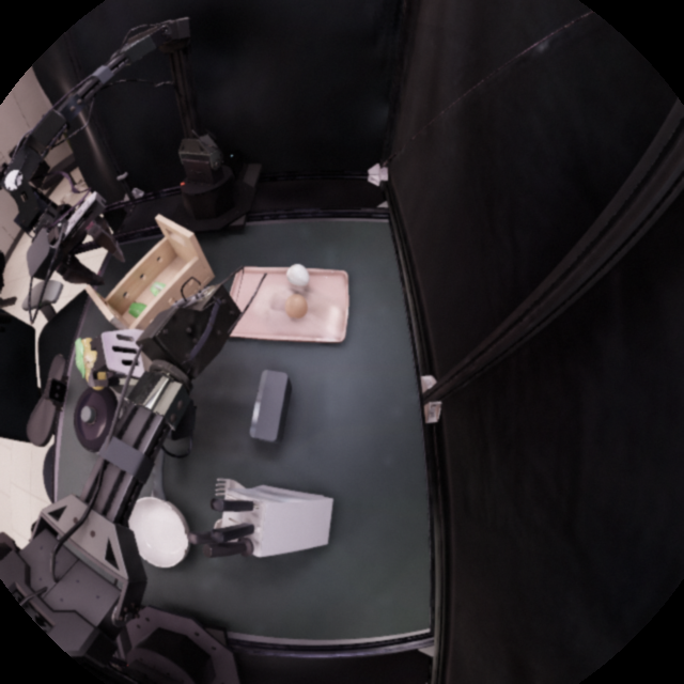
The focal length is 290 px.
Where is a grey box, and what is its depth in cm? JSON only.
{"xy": [270, 397], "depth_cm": 38.7}
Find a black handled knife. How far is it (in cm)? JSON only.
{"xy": [220, 532], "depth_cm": 20.9}
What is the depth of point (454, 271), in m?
0.357
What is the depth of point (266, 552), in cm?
24.3
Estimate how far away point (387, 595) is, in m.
0.314
